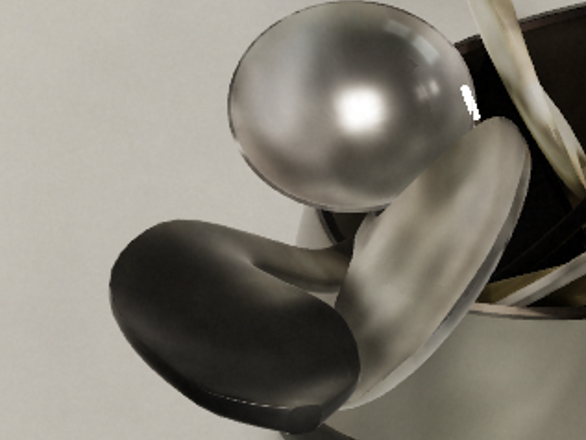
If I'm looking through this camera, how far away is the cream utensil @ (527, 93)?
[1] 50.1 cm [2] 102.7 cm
[1]
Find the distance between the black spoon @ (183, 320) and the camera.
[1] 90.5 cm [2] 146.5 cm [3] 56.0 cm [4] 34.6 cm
[4]
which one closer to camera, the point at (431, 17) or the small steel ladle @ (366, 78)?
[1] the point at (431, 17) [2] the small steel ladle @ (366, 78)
[2]
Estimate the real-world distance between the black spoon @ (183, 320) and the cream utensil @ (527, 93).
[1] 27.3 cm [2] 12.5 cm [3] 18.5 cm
[3]
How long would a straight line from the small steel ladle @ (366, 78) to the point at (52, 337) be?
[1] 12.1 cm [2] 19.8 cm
[2]
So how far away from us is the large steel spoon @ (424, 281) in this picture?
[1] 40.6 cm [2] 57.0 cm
[1]
